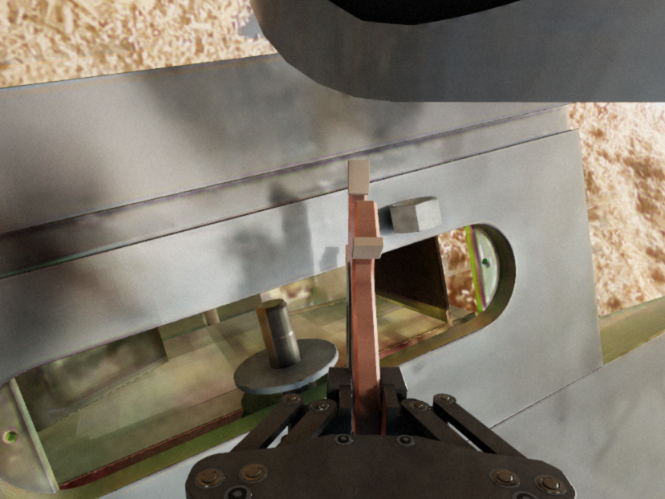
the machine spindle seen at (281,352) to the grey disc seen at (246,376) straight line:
3.3 cm.
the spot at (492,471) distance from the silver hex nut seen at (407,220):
21.8 cm.
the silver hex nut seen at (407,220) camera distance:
31.6 cm.
